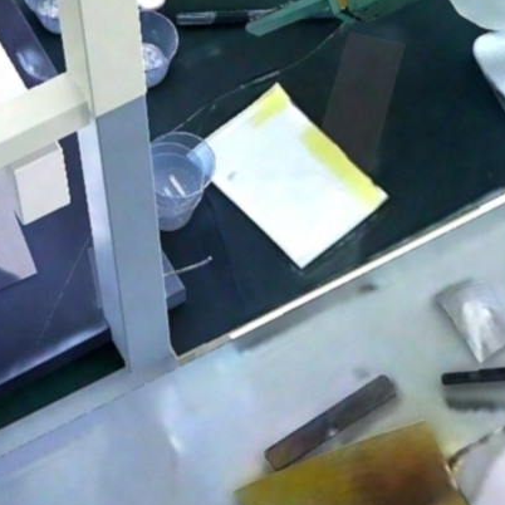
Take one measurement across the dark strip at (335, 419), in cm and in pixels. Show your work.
True size ~ 12.6 cm
Opposite edges: (269, 463), (391, 383)
Size in the image = sqrt((391 - 269)**2 + (463 - 383)**2) = 146 px
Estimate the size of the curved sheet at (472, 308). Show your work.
True size ~ 6.7 cm
Opposite edges: (458, 286), (499, 348)
Size in the image = sqrt((499 - 458)**2 + (348 - 286)**2) = 74 px
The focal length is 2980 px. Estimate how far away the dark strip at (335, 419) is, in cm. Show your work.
Depth = focal length * true size / size in the image = 2980 * 12.6 / 146 = 257.2 cm
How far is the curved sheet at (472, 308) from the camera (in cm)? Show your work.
Depth = focal length * true size / size in the image = 2980 * 6.7 / 74 = 269.8 cm
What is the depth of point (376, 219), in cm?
259.0
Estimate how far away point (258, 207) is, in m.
2.591
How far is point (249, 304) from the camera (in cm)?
255.4
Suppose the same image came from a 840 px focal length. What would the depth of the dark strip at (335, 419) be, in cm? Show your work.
Depth = focal length * true size / size in the image = 840 * 12.6 / 146 = 72.5 cm
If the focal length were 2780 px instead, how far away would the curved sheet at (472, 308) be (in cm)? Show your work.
Depth = focal length * true size / size in the image = 2780 * 6.7 / 74 = 251.7 cm
